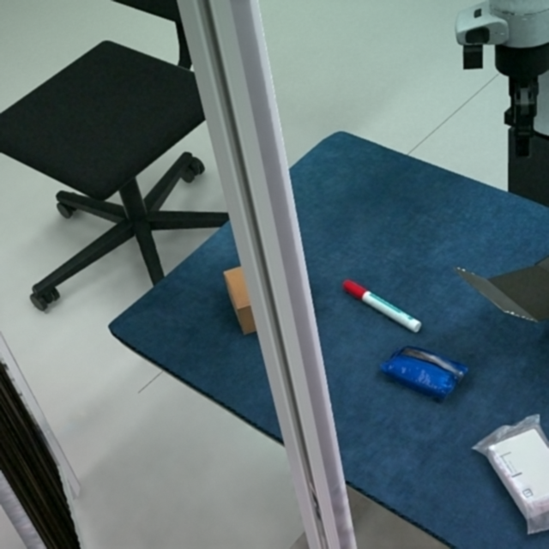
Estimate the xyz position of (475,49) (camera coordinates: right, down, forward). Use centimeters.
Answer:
(25.9, -29.0, 134.5)

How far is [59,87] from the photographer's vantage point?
103.22 inches

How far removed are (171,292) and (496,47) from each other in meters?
0.659

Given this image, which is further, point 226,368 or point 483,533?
point 226,368

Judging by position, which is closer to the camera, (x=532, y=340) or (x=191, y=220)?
(x=532, y=340)

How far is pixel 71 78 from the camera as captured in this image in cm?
264.4

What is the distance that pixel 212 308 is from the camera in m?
1.670

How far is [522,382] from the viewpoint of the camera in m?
1.473

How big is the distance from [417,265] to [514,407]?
315 mm

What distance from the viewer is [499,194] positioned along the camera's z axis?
5.760 ft

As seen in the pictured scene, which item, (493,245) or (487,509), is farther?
(493,245)

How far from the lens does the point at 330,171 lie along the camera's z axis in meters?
1.865

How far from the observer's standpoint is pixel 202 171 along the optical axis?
10.038 feet

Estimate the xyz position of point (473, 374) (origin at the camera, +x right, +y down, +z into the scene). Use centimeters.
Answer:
(28.5, 14.3, 149.6)

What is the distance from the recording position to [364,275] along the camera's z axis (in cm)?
166.9

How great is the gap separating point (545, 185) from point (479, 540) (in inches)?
31.64

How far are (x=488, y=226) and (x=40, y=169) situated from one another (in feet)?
3.830
